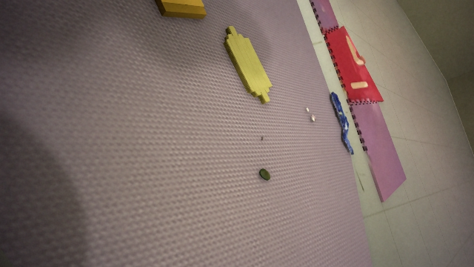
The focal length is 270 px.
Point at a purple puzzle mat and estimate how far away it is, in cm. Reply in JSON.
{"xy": [372, 146], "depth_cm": 90.6}
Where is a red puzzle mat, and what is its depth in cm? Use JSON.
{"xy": [356, 72], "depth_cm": 106.5}
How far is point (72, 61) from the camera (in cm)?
33.6
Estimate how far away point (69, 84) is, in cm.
32.5
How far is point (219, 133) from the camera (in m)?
0.463
